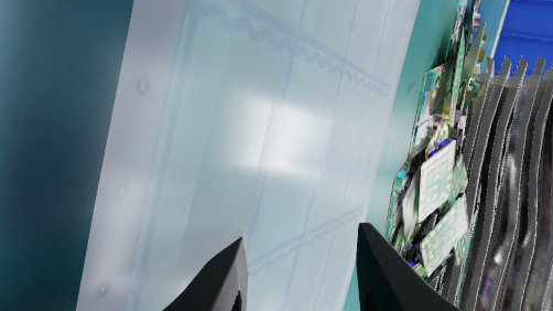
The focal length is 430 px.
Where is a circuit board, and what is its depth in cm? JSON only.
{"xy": [435, 75], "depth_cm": 29.3}
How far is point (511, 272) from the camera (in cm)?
44.1
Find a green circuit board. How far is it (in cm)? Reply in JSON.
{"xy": [437, 247], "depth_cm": 36.5}
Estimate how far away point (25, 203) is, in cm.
6.0
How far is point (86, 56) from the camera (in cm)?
6.3
